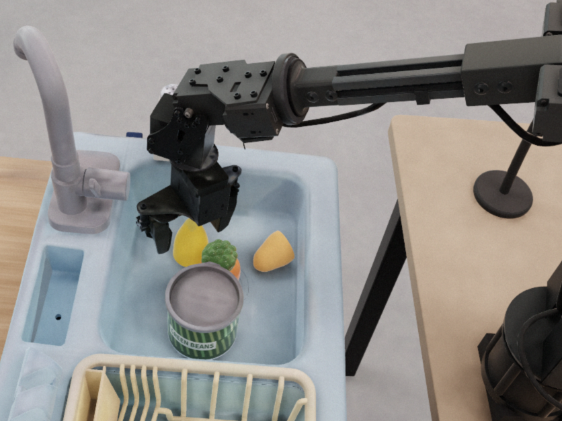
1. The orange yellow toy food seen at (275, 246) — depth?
Its depth is about 0.686 m.
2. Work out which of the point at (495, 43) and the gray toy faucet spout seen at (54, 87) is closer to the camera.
Going with the point at (495, 43).
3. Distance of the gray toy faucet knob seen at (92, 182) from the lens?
That's 0.584 m.
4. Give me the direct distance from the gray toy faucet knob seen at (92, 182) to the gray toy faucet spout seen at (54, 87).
0.082 m
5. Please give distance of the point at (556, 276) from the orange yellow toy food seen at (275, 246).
They're about 0.251 m apart.
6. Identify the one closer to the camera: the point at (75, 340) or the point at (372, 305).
It looks like the point at (75, 340) is nearer.
